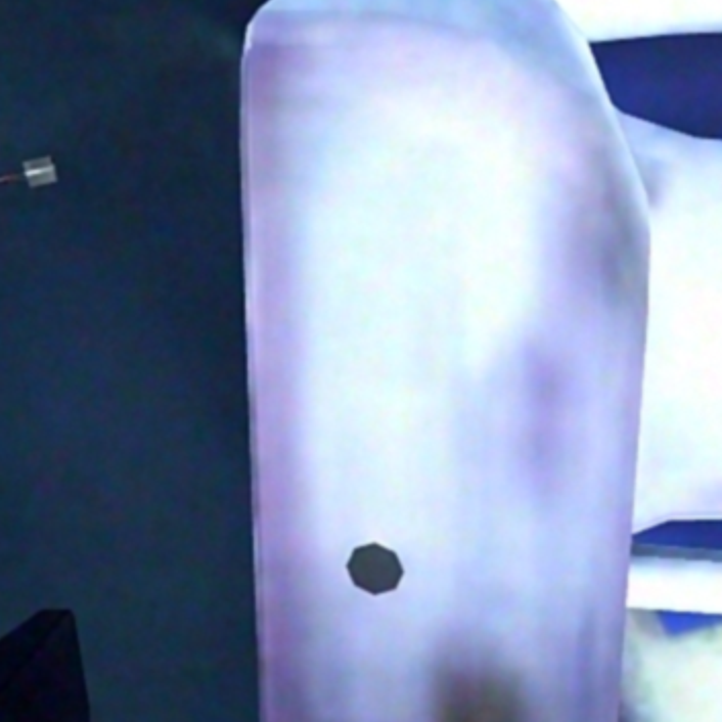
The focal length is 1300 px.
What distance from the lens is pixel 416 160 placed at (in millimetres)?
70

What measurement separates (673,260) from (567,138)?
0.090 meters

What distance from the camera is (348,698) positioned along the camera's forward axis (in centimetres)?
8.2

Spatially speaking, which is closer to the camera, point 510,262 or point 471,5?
point 510,262

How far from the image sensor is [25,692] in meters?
0.101

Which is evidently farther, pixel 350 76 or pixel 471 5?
pixel 471 5

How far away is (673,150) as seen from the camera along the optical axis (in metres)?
0.168

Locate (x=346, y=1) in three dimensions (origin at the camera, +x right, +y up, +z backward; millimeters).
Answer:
(-1, 23, -82)

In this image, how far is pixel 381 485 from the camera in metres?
0.077

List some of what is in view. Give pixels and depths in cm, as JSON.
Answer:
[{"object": "housing", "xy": [414, 620], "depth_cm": 8.0}]

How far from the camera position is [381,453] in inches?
3.00

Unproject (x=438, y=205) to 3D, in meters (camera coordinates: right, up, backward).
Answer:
(0.004, 0.009, -0.071)

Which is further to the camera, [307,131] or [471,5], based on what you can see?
[471,5]

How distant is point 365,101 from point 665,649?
18.2 cm

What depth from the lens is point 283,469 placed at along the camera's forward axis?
0.078 m

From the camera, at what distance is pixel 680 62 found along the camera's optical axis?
0.198m
